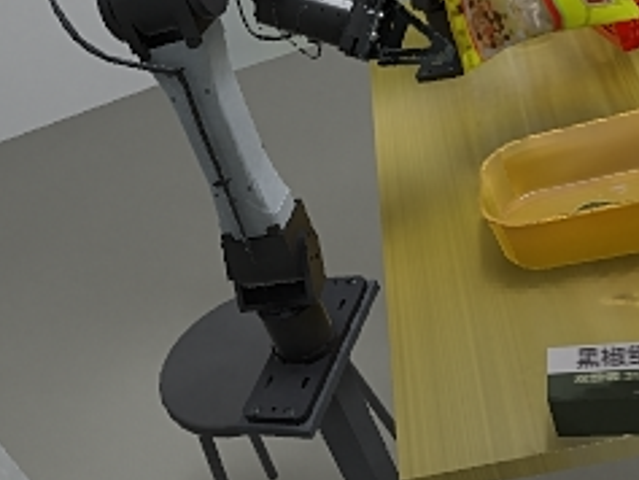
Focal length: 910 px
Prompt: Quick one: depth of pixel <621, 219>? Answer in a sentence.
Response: The distance from the camera to pixel <621, 219> comes out to 85 cm.

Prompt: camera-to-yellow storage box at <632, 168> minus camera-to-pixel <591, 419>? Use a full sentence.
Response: Seen from the camera, the yellow storage box at <632, 168> lies further off than pixel <591, 419> by about 26 cm.

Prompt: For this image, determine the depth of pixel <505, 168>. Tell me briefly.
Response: Pixel <505, 168> has a depth from the camera of 99 cm.

